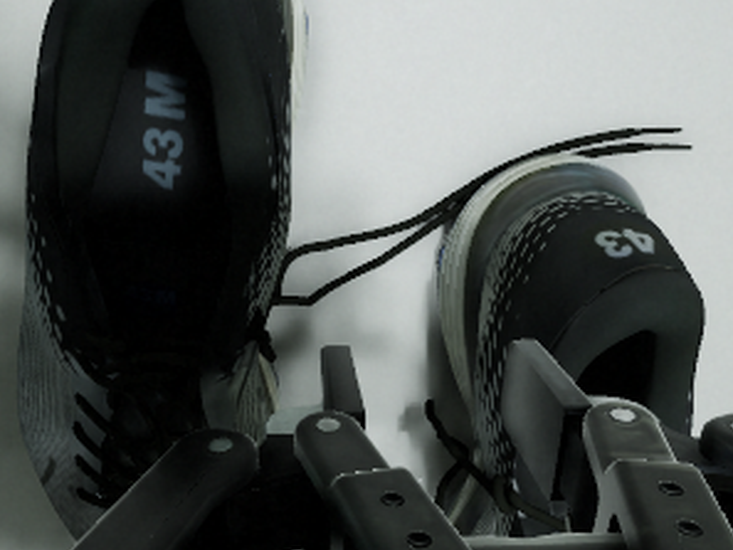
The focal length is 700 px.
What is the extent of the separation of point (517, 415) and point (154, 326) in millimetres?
123

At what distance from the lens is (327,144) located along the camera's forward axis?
296 mm

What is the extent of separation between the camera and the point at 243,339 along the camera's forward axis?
0.723 feet

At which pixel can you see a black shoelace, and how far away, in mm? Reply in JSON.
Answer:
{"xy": [445, 203], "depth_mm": 304}

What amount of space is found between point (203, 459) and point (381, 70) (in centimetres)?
21.5

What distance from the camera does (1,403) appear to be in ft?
1.000

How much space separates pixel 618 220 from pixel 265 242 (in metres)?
0.117

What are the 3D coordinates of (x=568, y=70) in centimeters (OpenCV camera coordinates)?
(7.8, -7.8, 30.2)

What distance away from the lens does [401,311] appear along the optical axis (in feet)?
1.050

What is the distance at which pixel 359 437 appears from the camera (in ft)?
0.377

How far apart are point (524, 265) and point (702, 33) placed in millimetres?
129

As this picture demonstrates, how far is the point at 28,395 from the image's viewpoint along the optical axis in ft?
0.834

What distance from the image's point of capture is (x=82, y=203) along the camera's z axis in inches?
8.26

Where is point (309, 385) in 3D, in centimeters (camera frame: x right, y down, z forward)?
(-2.8, 5.3, 32.4)

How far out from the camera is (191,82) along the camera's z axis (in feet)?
0.840
